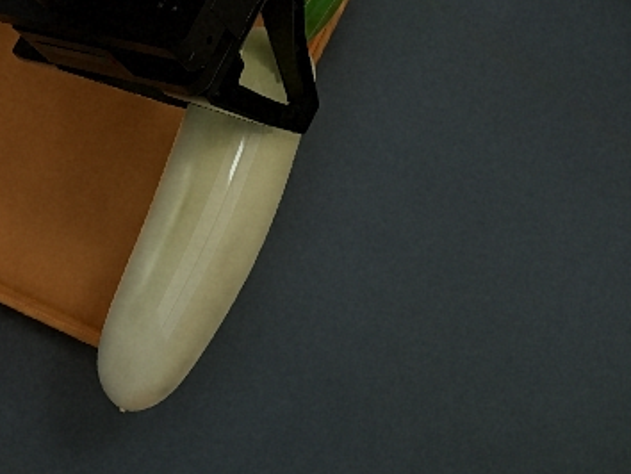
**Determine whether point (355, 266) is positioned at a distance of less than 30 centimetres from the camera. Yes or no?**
no

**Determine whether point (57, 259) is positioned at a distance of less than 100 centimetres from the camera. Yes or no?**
yes

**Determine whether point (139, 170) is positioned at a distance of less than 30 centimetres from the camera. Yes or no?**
no

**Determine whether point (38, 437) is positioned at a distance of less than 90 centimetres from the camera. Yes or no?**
yes

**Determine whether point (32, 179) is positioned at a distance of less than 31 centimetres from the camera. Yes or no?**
no

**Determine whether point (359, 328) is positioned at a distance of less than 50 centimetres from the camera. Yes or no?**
no

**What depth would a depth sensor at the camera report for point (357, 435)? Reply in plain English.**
Point (357, 435) sits about 63.2 centimetres away.

